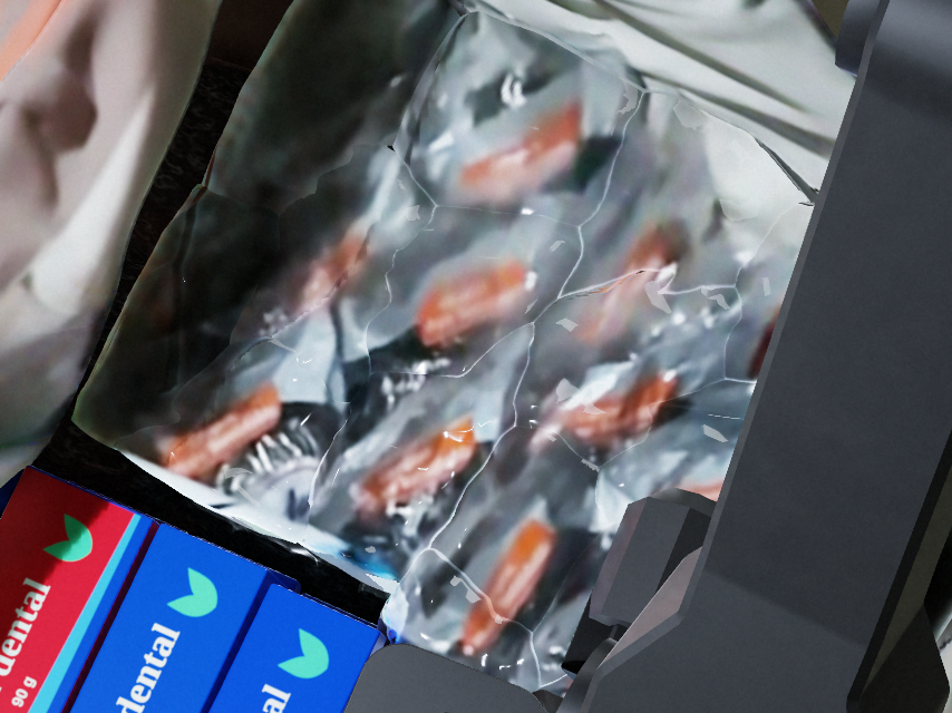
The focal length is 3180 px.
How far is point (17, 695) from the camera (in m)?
0.901
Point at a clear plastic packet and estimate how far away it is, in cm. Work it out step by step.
Position in the image: (336, 311)
Edges: (297, 361), (386, 145)
Span in pixels = √((386 − 297)² + (361 − 145)²) = 234 px
Real span ≈ 7.0 cm
Distance from the camera = focal length × real span ÷ span in pixels = 3180 × 7.0 ÷ 234 = 95.1 cm
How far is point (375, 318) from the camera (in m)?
0.923
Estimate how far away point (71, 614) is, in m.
0.904
